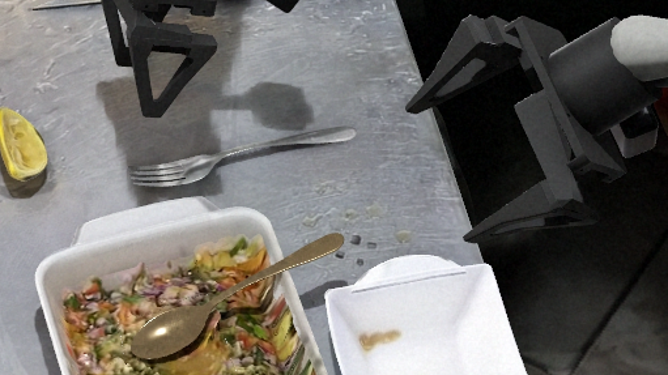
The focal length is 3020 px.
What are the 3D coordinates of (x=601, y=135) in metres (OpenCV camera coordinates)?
(0.163, -0.032, 1.835)

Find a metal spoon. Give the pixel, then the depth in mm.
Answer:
(169,335), 2300 mm

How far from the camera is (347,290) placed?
2300mm

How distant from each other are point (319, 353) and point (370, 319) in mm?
73

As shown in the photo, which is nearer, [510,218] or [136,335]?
[510,218]

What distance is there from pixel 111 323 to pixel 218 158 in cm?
19.6

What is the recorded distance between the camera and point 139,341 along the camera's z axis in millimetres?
2295

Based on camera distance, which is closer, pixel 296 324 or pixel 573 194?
pixel 573 194

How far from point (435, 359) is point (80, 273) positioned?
0.926 ft

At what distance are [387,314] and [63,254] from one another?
0.25 m

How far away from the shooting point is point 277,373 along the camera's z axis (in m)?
2.29

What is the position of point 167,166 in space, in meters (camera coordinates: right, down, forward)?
(-0.134, -0.017, 2.443)

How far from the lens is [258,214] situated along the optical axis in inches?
92.00

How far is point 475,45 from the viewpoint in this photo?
1828 millimetres

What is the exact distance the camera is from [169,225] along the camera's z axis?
91.78 inches

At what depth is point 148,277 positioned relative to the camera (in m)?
2.35

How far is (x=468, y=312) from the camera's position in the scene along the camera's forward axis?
2.32 meters
